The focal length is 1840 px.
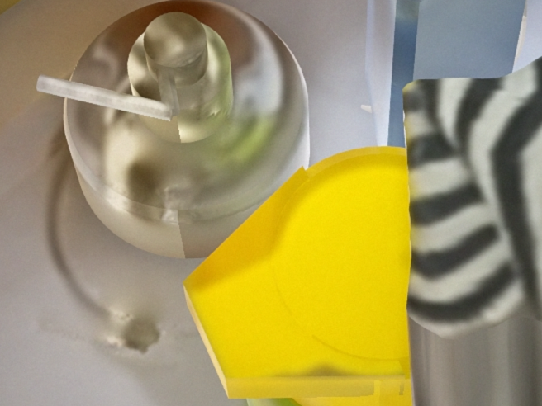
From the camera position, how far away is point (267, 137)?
1.722 feet

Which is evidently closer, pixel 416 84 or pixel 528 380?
pixel 528 380

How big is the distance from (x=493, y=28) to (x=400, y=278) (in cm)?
9.9

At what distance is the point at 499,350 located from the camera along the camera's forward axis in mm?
407

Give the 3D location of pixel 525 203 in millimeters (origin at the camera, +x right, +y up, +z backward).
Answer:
(59, 0, -425)

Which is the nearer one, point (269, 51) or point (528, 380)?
point (528, 380)

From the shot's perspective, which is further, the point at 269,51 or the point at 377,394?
the point at 269,51

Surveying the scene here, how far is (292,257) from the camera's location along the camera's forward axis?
434 millimetres

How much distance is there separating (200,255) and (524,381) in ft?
0.515

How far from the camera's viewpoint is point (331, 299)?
16.92 inches

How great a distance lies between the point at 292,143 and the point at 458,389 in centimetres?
13.8

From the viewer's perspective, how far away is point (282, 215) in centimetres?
43.9

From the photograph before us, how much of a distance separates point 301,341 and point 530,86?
8.7 cm

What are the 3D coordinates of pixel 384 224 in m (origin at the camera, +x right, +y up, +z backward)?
(0.027, -0.005, -0.437)

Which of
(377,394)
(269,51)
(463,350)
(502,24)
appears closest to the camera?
(463,350)

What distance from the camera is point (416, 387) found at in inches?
16.25

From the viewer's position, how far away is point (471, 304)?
1.335 feet

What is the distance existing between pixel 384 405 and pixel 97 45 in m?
0.160

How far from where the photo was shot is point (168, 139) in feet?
1.722

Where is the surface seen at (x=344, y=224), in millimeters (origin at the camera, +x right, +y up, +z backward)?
(18, -5, -437)

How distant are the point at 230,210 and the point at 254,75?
41 millimetres

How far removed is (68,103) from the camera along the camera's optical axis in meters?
0.533

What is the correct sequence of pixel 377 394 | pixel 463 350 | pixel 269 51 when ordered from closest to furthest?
1. pixel 463 350
2. pixel 377 394
3. pixel 269 51
